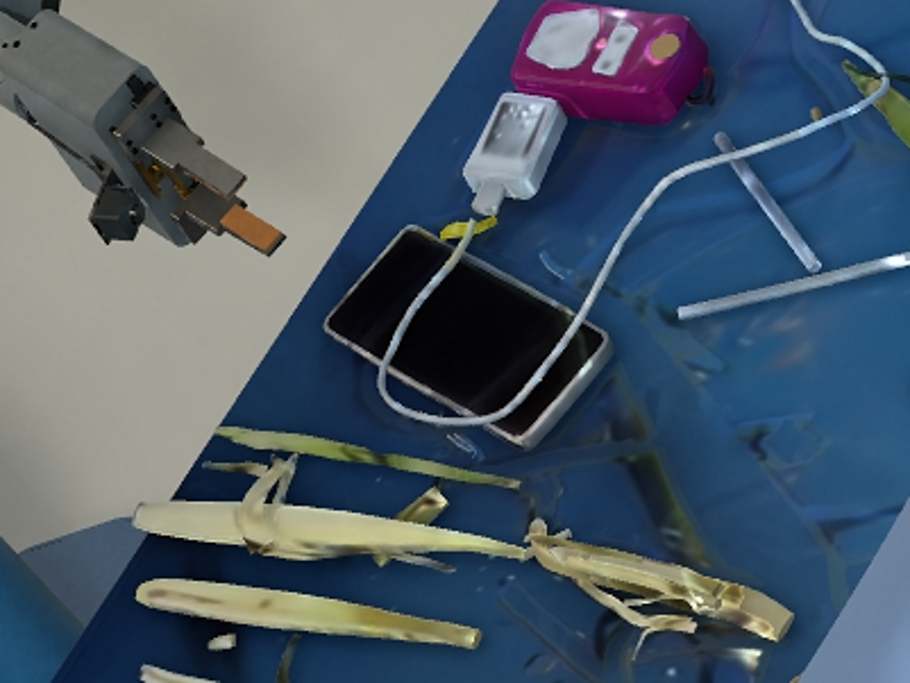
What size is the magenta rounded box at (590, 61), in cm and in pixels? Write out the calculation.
True size ≈ 11.4 cm
Edges: (517, 52), (714, 77)
Size in the image = √((714 − 517)² + (77 − 52)²) = 199 px
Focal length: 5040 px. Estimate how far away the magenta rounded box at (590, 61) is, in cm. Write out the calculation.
Distance from the camera = focal length × true size ÷ size in the image = 5040 × 11.4 ÷ 199 = 288.7 cm
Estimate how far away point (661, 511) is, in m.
2.586
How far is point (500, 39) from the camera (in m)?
2.833
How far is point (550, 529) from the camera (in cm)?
260.7
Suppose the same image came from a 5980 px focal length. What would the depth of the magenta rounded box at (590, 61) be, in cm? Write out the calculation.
Distance from the camera = focal length × true size ÷ size in the image = 5980 × 11.4 ÷ 199 = 342.6 cm
